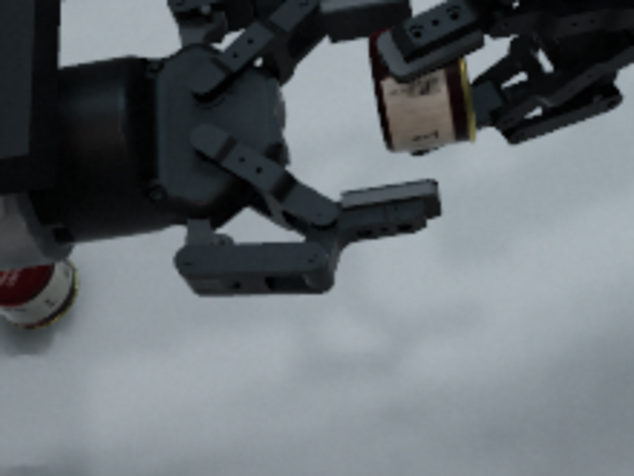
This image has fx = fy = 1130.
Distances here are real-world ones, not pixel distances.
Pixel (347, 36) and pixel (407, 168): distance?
roughly 0.218 meters
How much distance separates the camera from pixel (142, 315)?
0.687 meters from the camera.
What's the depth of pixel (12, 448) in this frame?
Looks like 0.665 meters.
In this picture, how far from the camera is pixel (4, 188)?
Around 0.409 meters.
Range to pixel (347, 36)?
About 0.490 meters.
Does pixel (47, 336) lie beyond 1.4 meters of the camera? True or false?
false
